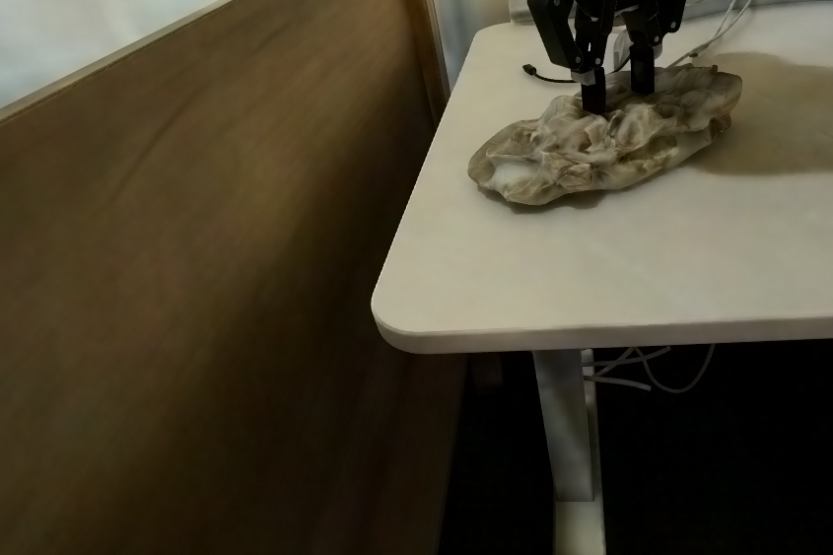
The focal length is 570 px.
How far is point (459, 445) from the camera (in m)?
1.235
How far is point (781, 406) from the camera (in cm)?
118.6
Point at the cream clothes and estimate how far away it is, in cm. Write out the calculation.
Pixel: (624, 151)
Edge pixels: (485, 189), (739, 76)
Size in pixels = sqrt((739 - 485)^2 + (189 - 76)^2) = 278 px
Physical size ≈ 23.4 cm
Depth = focal length * physical size / size in pixels = 570 * 23.4 / 278 = 48.0 cm
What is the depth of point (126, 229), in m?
0.295
